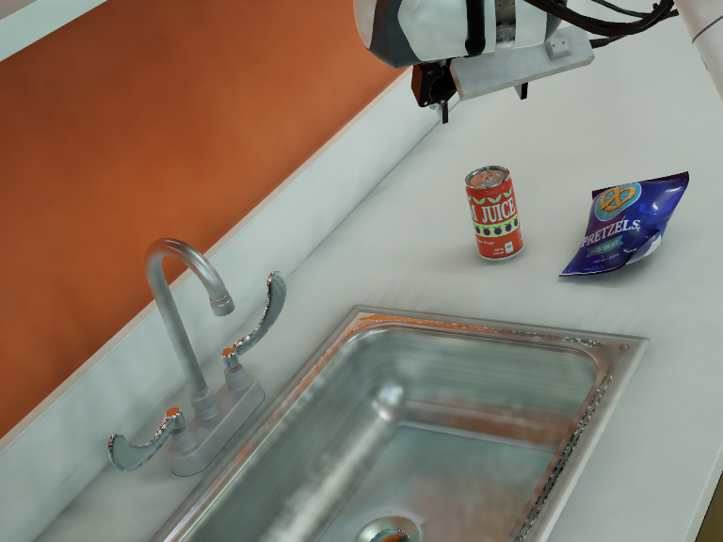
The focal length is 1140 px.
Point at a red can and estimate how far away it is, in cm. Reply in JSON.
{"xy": [506, 232], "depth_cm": 136.3}
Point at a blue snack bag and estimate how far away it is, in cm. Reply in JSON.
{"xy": [621, 214], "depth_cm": 129.6}
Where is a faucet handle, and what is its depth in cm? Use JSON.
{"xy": [137, 454], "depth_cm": 108.3}
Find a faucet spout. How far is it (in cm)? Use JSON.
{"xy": [216, 286], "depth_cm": 105.6}
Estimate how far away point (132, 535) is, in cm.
109.7
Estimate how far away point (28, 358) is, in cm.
111.9
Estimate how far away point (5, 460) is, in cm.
108.3
